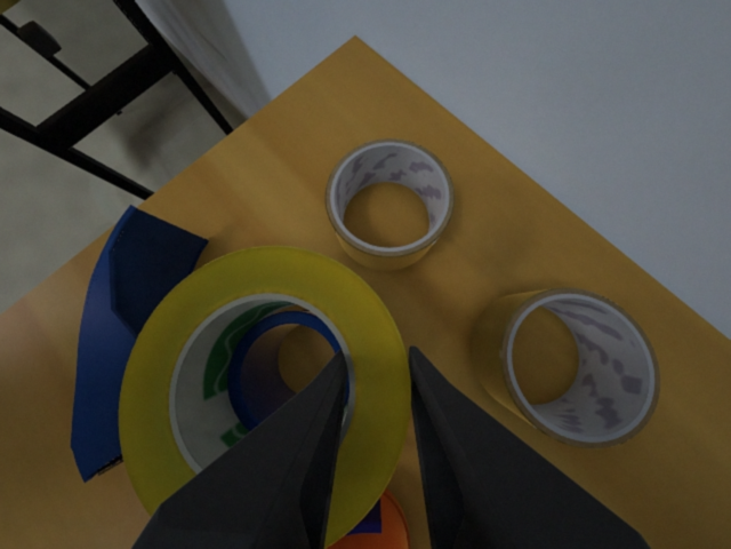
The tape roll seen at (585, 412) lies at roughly 15 centimeters from the camera.
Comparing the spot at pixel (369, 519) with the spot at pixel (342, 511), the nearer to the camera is the spot at pixel (342, 511).
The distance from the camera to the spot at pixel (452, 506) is 7 centimeters.
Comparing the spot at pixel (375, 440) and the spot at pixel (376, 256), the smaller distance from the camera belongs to the spot at pixel (375, 440).
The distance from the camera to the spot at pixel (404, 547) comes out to 13 centimeters.
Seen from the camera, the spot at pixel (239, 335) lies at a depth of 14 centimeters.
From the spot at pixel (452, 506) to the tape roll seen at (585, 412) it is 14 centimeters.
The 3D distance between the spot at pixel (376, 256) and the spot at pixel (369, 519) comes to 14 centimeters.
